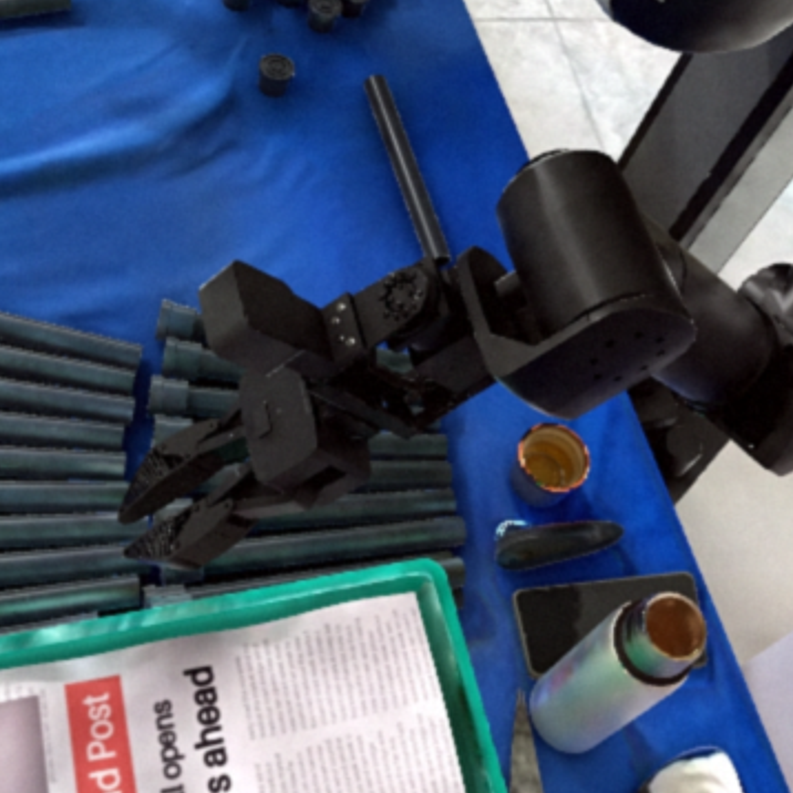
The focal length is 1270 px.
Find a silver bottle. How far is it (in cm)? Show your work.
Pixel: (672, 634)
Edge pixels: (586, 636), (650, 707)
Size in pixels = √((650 - 586)² + (707 - 636)²) = 96 px
Physical size ≈ 6.5 cm
Depth = focal length × physical size / size in pixels = 1270 × 6.5 / 96 = 86.0 cm
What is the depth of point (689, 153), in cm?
131.2
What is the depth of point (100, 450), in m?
1.024
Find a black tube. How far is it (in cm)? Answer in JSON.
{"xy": [406, 171], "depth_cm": 124.8}
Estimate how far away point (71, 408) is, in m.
1.026
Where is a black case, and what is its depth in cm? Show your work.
Pixel: (521, 550)
Edge pixels: (493, 546), (608, 546)
Size in pixels = 608 - 493 = 115 px
Physical size ≈ 9.8 cm
Depth = focal length × physical size / size in pixels = 1270 × 9.8 / 115 = 108.2 cm
